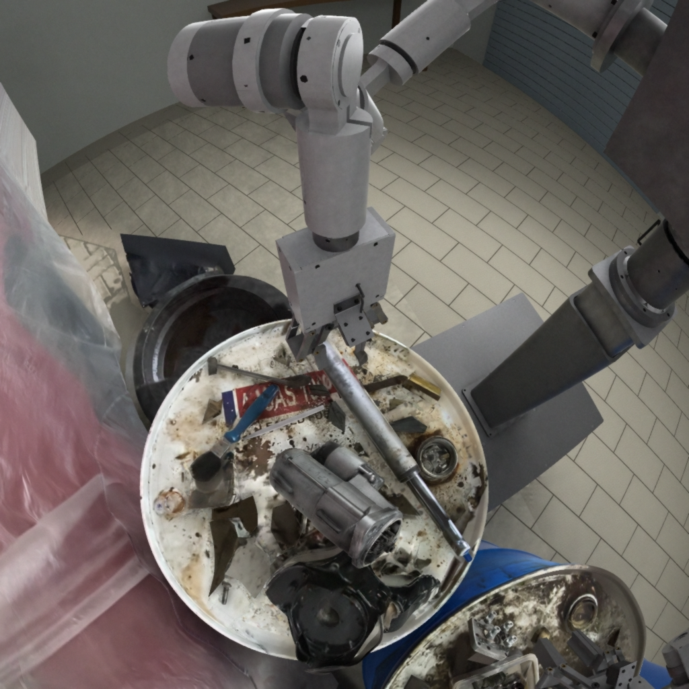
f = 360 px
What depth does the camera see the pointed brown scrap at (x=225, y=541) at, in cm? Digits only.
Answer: 50.0
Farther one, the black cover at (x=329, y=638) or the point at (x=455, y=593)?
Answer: point at (x=455, y=593)
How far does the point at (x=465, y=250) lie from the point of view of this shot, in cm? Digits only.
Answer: 179.9
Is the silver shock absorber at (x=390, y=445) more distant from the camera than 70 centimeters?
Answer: no
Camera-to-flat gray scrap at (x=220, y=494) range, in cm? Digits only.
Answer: 51.7
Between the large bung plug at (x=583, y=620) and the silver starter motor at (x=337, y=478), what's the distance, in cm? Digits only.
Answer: 56.2
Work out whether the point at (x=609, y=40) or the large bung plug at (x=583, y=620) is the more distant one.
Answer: large bung plug at (x=583, y=620)
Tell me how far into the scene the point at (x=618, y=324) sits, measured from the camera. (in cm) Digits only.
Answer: 45.0
